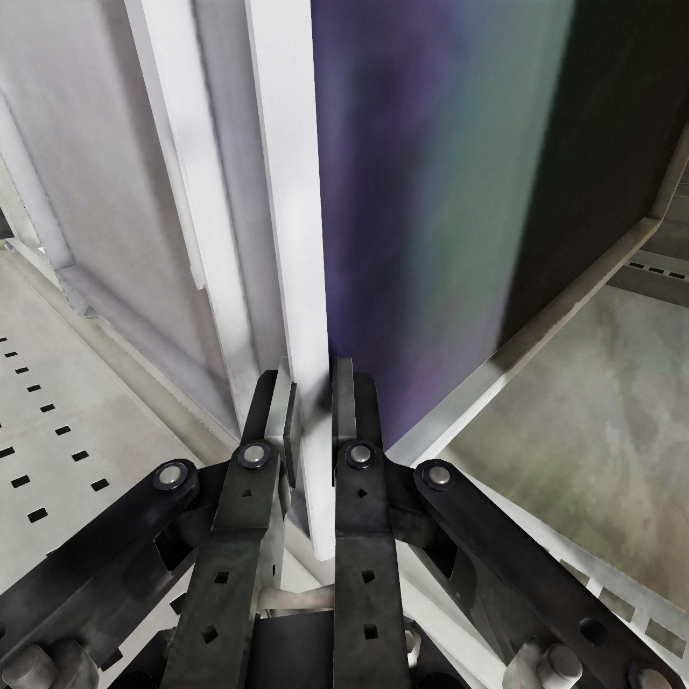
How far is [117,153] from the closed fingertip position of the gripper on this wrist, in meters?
0.14

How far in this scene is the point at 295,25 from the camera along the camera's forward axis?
0.268 ft

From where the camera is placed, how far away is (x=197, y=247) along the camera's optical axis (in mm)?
133

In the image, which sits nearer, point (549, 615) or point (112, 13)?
point (549, 615)

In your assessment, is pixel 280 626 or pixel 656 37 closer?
pixel 280 626

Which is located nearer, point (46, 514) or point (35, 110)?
point (35, 110)

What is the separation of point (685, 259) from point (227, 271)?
736 mm

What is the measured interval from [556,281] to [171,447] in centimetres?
33.3

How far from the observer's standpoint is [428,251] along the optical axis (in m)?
0.18

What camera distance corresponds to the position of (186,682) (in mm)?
63

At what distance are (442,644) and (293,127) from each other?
258 mm

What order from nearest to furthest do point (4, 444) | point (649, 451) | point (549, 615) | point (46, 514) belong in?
point (549, 615), point (46, 514), point (4, 444), point (649, 451)

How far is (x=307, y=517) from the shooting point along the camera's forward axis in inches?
7.63

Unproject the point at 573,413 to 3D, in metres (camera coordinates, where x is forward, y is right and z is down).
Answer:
(0.424, 0.227, 0.068)

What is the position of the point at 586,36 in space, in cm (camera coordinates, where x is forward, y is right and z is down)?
(20.5, 11.7, -14.8)

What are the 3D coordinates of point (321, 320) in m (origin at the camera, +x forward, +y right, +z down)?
(0.123, -0.007, -0.007)

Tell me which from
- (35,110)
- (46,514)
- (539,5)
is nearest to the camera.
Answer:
(539,5)

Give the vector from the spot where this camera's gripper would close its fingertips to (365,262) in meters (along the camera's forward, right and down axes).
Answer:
(0.002, 0.016, -0.040)

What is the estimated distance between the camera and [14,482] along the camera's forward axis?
31.4cm

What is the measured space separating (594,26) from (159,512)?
0.28m

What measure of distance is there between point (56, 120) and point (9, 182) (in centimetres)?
64.1

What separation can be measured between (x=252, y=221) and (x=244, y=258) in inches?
0.66

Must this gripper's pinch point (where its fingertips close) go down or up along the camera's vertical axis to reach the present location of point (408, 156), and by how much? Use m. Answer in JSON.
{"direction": "up", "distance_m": 0.075}

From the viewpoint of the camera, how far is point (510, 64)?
166mm

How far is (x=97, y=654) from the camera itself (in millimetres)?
87

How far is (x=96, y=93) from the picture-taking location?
0.584ft

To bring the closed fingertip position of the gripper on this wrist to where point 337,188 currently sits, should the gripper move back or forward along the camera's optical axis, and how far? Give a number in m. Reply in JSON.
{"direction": "back", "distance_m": 0.022}
